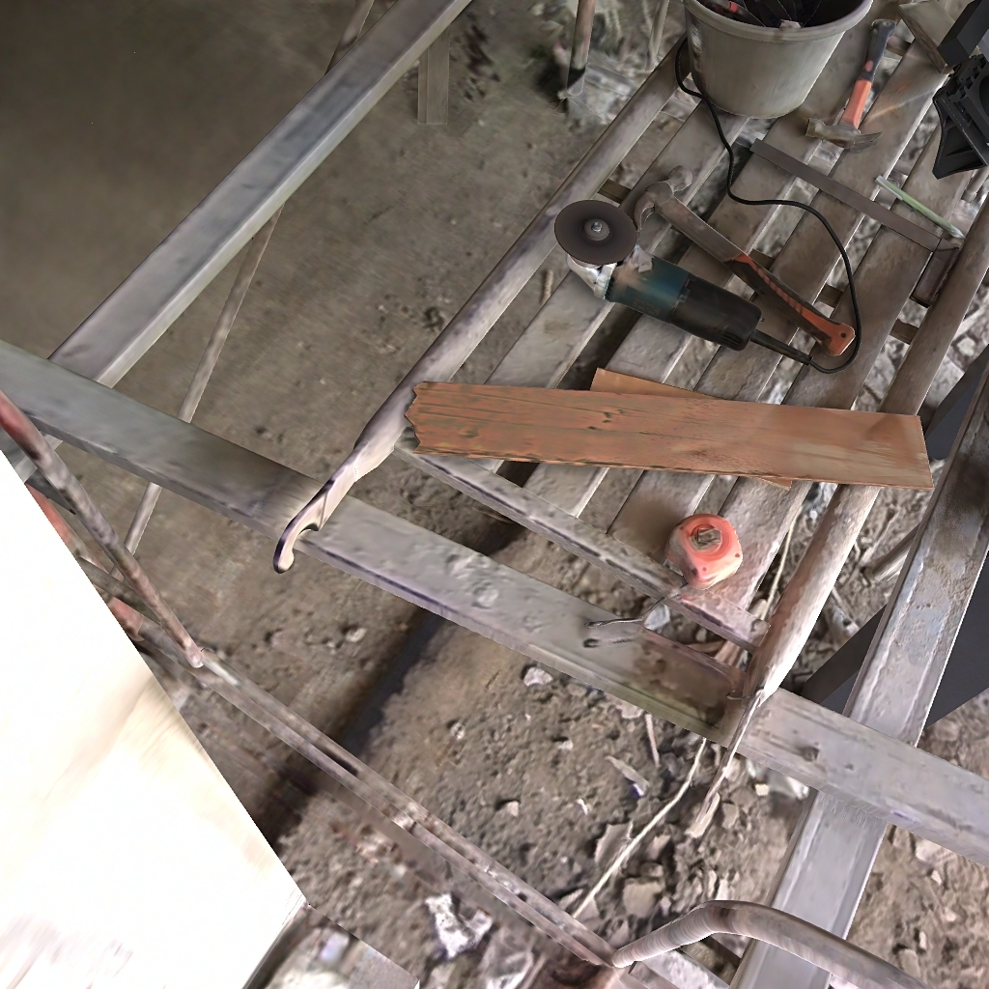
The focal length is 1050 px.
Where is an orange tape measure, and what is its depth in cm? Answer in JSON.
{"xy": [693, 553], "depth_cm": 109.4}
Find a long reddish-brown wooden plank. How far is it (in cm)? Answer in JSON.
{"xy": [606, 441], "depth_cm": 117.4}
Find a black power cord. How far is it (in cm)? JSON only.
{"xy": [852, 280], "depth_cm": 131.8}
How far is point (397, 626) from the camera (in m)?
2.038
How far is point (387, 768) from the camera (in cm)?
188.7
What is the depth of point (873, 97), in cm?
279.3
